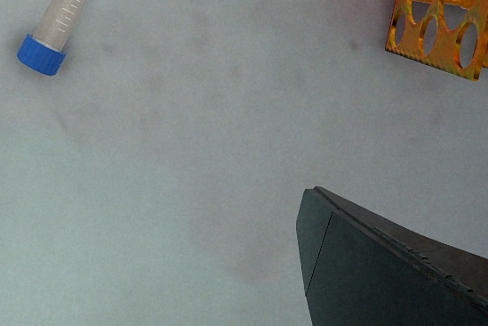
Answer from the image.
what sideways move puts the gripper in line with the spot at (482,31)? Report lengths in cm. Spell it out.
right by twelve centimetres
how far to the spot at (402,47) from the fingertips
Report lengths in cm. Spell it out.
twenty-four centimetres
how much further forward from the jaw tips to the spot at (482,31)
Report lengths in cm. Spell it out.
twelve centimetres
